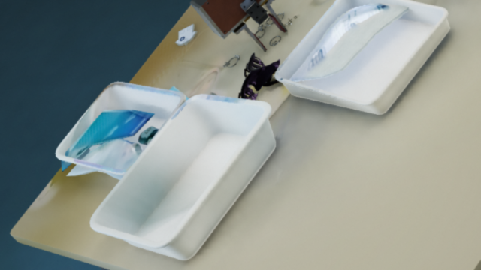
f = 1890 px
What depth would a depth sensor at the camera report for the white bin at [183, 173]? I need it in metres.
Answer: 3.39
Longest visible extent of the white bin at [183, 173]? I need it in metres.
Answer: 0.33
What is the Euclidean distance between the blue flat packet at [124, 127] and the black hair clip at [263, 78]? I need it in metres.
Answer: 0.30
